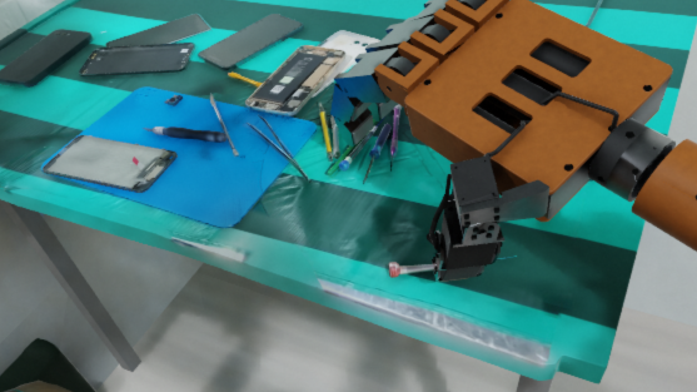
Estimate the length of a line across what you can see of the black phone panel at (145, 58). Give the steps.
Real size ~ 16.1 cm
Endpoints: (85, 62), (191, 56)
Size in pixels = sqrt((191 - 85)**2 + (62 - 56)**2) = 106 px
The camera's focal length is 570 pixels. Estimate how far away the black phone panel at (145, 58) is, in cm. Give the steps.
Depth = focal length * real size / size in pixels = 570 * 16.1 / 106 = 86.6 cm
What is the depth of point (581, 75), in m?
0.362
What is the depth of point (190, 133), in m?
0.668
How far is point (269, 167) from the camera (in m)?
0.626
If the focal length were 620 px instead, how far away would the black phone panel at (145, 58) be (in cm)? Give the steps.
Depth = focal length * real size / size in pixels = 620 * 16.1 / 106 = 94.2 cm
